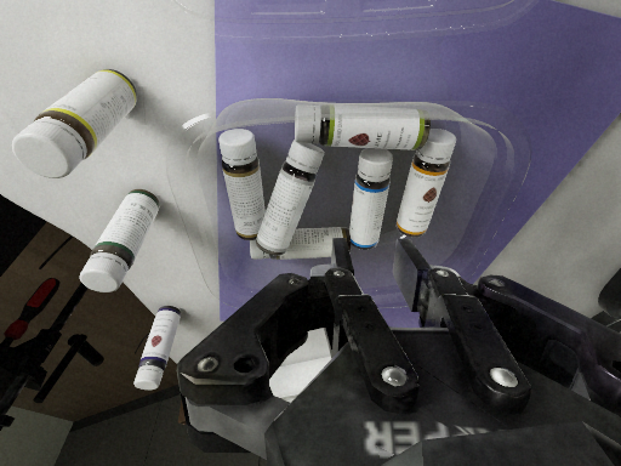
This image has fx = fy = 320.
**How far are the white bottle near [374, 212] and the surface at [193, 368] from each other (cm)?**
16.8 cm.

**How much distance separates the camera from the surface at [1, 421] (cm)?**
39.7 cm.

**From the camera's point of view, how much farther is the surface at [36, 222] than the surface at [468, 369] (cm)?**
53.4 cm.

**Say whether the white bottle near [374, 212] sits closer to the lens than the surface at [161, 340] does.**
Yes.

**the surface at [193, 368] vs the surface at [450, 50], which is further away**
The surface at [450, 50].

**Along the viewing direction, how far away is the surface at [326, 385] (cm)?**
8.1 cm.

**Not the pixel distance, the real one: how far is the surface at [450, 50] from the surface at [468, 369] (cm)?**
17.3 cm.

